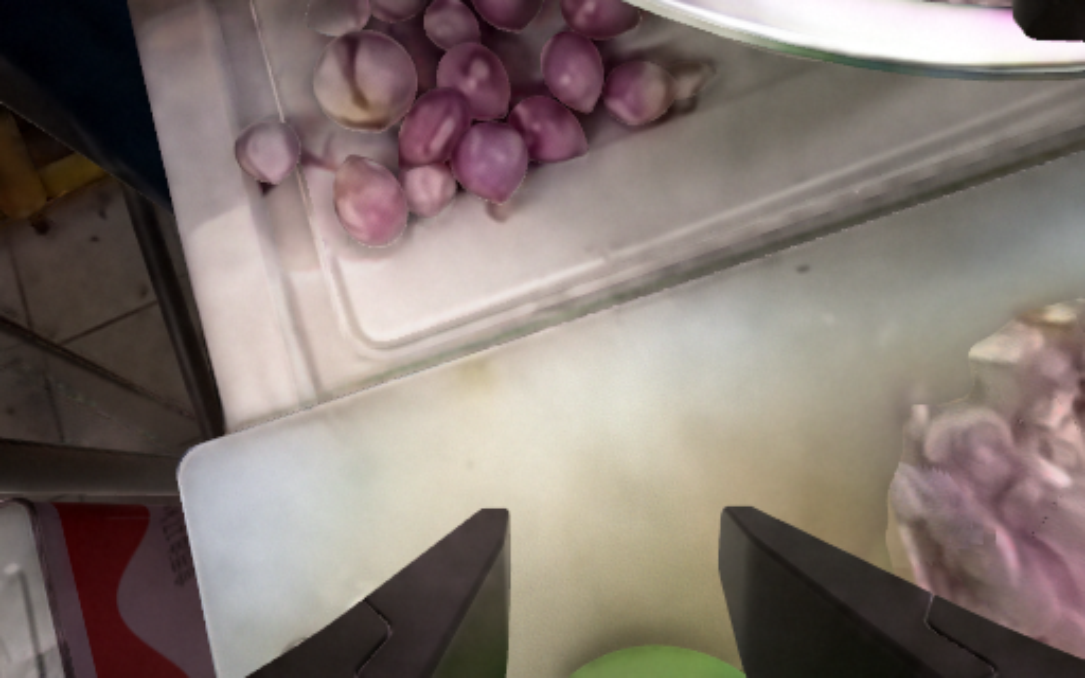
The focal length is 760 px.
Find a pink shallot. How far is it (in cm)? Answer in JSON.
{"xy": [363, 219], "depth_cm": 24.4}
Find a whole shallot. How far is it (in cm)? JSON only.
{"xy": [354, 94], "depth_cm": 24.8}
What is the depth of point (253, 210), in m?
0.272
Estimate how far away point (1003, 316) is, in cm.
23.1
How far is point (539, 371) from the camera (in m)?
0.237
